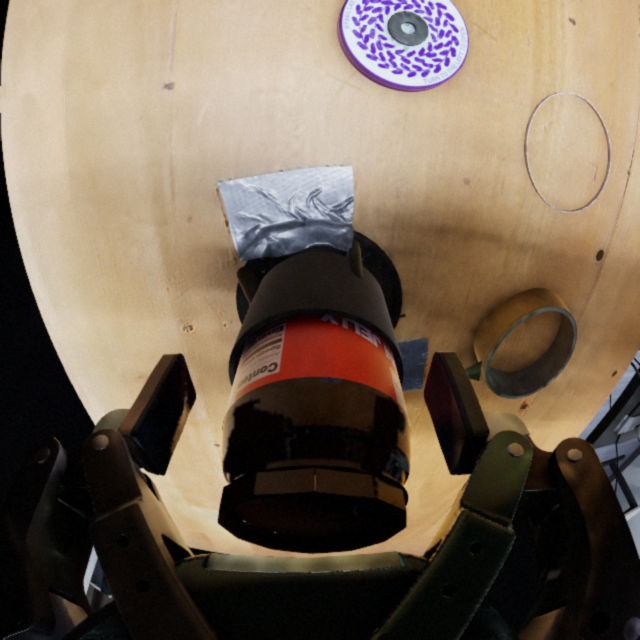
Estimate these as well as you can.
* **the black holder near (x=290, y=272)/the dark brown container near (x=303, y=402) farther from lens:** the black holder
* **depth to point (x=497, y=144):** 13.8 cm
* **point (x=226, y=551) depth value:** 51.1 cm
* **Distance (point (x=226, y=551), point (x=35, y=214)):** 65.6 cm
* **the dark brown container near (x=303, y=402) ↔ the black holder near (x=290, y=272) distance:** 7.8 cm
